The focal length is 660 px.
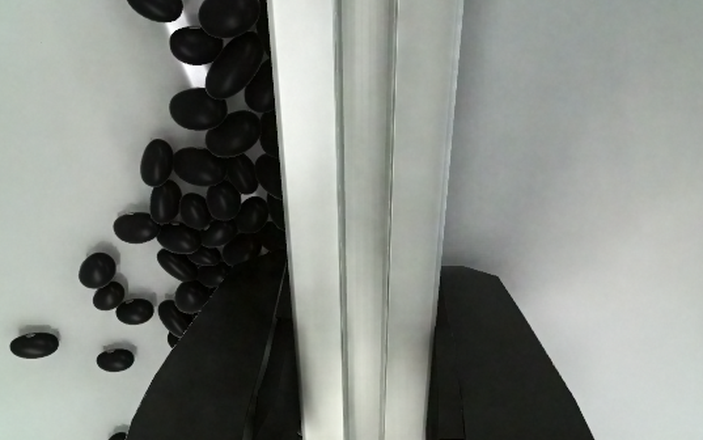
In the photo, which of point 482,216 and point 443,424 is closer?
point 443,424

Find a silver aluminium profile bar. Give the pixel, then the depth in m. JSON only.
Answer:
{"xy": [350, 215], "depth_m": 0.087}

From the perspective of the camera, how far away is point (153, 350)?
131mm

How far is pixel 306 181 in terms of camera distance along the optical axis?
0.08 metres

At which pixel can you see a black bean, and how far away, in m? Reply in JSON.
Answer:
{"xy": [220, 228], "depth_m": 0.108}

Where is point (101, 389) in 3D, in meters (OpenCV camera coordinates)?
(-0.052, 0.035, 0.138)

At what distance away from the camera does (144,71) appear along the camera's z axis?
96mm

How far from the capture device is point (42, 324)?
12.7 centimetres

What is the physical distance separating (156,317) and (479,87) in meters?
0.07

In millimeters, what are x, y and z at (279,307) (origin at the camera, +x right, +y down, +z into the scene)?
(-10, 12, 94)

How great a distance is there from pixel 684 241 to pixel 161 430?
0.293 ft

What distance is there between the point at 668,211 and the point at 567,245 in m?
0.02

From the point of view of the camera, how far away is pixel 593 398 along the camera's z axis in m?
0.14

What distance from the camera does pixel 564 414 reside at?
7.8cm

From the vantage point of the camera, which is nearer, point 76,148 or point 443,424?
point 443,424

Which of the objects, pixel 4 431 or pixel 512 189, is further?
pixel 4 431

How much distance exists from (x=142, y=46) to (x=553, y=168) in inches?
2.57

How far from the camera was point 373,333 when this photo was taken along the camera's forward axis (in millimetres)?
100

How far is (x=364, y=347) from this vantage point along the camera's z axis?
10.1cm
